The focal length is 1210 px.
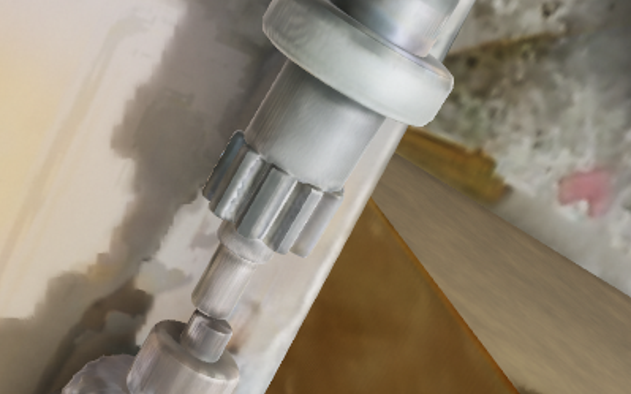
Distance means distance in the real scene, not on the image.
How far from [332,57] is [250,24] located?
0.045 meters

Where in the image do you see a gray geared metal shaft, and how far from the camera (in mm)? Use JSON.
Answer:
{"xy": [388, 38], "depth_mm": 249}

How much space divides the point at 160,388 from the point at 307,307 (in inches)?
2.31

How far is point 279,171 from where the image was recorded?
0.256m

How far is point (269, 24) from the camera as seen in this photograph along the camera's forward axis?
0.252m

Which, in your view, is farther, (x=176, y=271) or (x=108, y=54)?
(x=176, y=271)

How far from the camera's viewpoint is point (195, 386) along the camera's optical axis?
26.9 cm

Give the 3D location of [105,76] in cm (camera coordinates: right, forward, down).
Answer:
(-4.8, 27.7, -2.7)

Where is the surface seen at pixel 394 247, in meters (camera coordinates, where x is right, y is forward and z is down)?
(0.037, 0.559, 0.023)

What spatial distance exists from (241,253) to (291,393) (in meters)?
0.318

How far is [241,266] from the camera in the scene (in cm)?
27.2

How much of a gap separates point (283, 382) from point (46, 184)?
0.321m

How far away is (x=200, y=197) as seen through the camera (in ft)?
0.970

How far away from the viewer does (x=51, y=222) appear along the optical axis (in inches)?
11.33

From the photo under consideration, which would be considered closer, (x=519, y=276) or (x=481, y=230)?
(x=519, y=276)

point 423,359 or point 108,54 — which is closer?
point 108,54

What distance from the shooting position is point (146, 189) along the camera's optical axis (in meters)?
0.291

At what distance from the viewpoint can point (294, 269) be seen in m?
0.311
